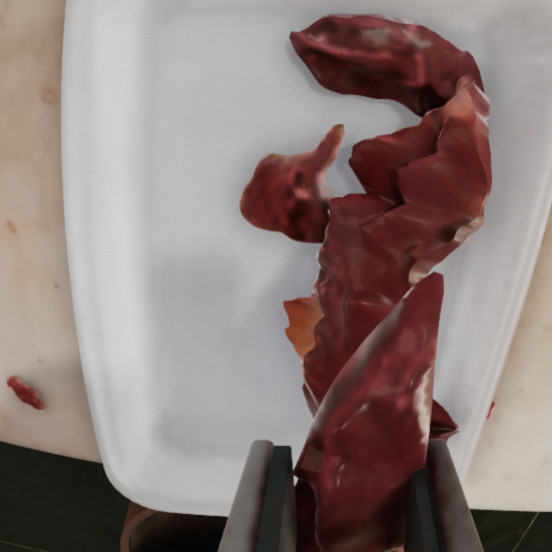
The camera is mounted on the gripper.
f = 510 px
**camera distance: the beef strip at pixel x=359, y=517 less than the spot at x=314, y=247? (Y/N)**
Y

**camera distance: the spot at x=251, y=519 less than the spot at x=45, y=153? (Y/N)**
Y

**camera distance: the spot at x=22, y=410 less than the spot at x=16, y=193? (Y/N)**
N

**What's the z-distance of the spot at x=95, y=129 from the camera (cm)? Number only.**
13.8

